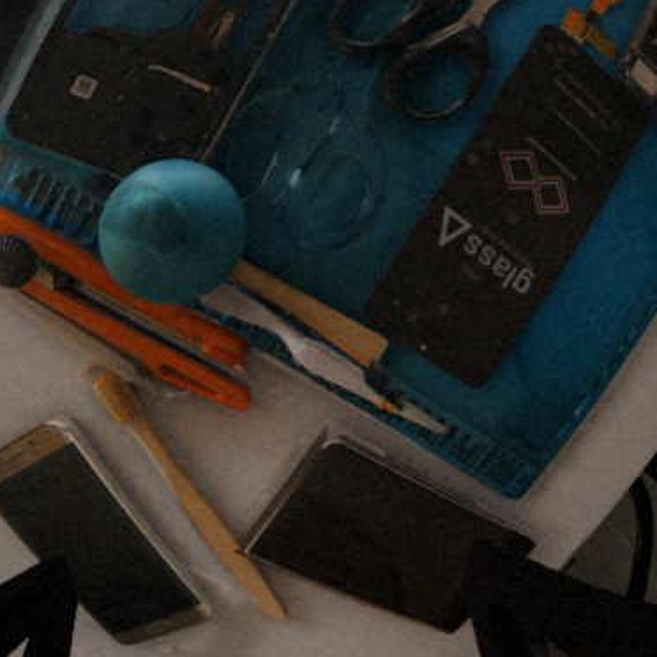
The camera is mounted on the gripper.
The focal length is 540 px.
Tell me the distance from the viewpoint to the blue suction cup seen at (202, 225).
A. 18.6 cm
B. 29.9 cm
A.
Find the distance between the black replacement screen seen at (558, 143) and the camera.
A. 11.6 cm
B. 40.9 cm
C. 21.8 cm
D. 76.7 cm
C.
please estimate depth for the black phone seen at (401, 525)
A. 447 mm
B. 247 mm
B.
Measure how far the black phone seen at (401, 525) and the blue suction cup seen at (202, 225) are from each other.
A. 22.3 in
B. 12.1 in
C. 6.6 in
C.
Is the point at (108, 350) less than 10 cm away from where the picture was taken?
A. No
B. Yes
A.
